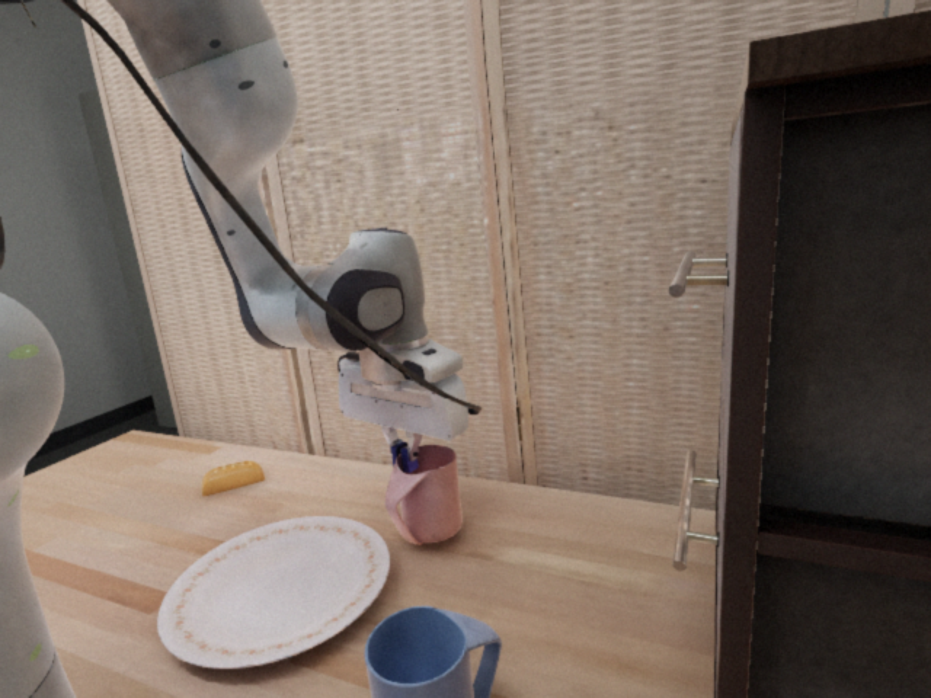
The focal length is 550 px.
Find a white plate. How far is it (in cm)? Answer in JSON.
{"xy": [240, 586], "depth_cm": 65.5}
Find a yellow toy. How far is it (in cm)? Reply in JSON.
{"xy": [218, 482], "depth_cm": 89.9}
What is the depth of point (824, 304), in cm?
25.8
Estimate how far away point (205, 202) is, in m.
0.555
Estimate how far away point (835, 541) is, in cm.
26.5
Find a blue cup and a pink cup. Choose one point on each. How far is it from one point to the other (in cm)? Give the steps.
Blue cup: at (416, 634), depth ≈ 46.3 cm
Pink cup: at (434, 490), depth ≈ 68.5 cm
Difference across the image ≈ 6.4 cm
Depth difference = 68.5 - 46.3 = 22.2 cm
Straight-line distance = √(difference across the image² + depth difference²) = √(6.4² + 22.2²) = 23.1 cm
